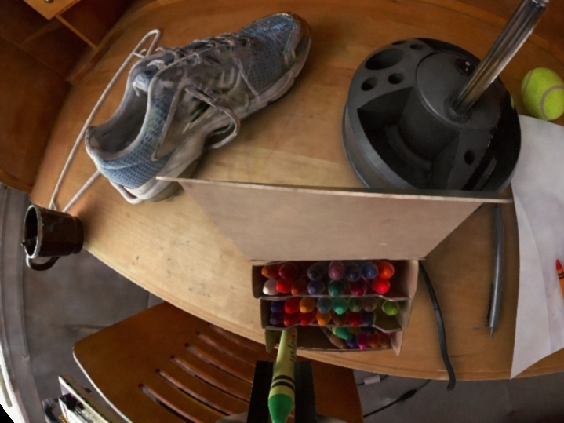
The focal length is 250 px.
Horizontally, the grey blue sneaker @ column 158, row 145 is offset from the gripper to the left.
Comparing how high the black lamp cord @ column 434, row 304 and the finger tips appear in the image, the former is higher.
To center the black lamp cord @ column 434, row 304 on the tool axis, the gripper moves 125 mm right and 50 mm down.
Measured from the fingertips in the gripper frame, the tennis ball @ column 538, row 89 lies 257 mm right, 158 mm up and 125 mm forward.
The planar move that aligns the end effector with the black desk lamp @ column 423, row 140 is 99 mm right and 88 mm up.
